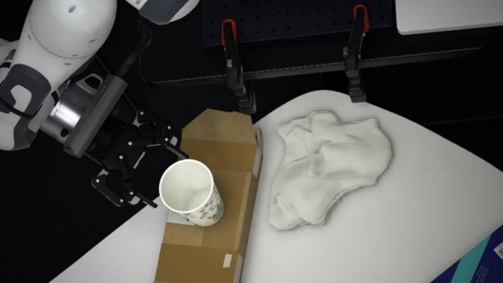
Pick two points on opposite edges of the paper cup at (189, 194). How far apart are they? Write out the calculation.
Physical span: about 8.2 cm
Edge pixels: (165, 204), (215, 185)
Apparent span = sqrt((215 - 165)^2 + (204 - 185)^2) = 53 px
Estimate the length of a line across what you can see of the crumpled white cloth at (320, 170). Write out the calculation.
Physical span: about 15.9 cm
Edge pixels: (279, 167), (378, 176)
Apparent span = sqrt((378 - 279)^2 + (176 - 167)^2) = 99 px
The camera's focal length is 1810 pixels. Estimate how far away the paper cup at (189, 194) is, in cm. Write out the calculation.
Depth = focal length * physical span / apparent span = 1810 * 8.2 / 53 = 280.0 cm
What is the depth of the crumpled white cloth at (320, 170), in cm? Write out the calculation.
Depth = focal length * physical span / apparent span = 1810 * 15.9 / 99 = 290.7 cm
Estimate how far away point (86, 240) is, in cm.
371.5
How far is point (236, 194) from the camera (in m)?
2.86
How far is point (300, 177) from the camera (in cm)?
288.2
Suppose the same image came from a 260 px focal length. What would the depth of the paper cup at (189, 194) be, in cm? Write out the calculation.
Depth = focal length * physical span / apparent span = 260 * 8.2 / 53 = 40.2 cm
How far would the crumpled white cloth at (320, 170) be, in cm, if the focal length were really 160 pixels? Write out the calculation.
Depth = focal length * physical span / apparent span = 160 * 15.9 / 99 = 25.7 cm
